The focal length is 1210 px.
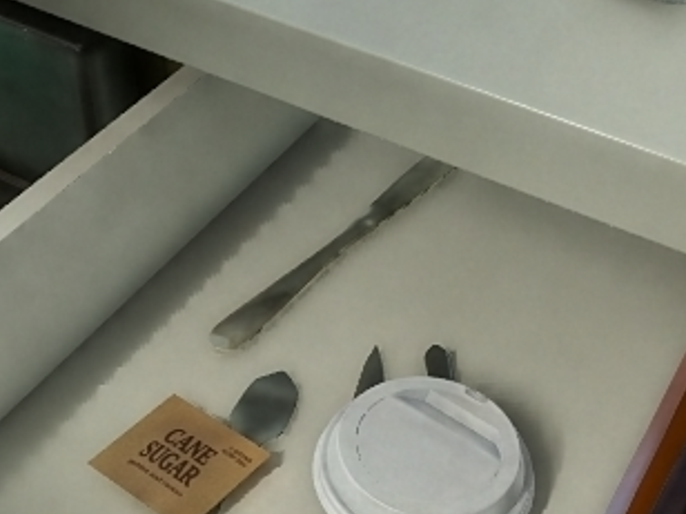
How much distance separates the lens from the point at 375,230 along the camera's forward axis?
62.6 centimetres

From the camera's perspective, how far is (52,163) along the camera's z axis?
0.638 metres

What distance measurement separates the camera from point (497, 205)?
0.642m

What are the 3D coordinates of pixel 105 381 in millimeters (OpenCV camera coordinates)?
(-106, 56, 550)

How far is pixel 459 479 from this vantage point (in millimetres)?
478

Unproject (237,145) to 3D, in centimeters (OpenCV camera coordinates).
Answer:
(-5.4, -5.7, 62.6)

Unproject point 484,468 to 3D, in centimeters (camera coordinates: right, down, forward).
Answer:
(5.7, 8.6, 48.3)

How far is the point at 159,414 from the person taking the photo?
1.749 ft

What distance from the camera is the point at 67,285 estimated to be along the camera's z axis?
54.1 centimetres

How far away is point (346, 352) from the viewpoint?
563 mm

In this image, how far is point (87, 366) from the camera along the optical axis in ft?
1.827

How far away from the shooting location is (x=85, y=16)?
21.71 inches
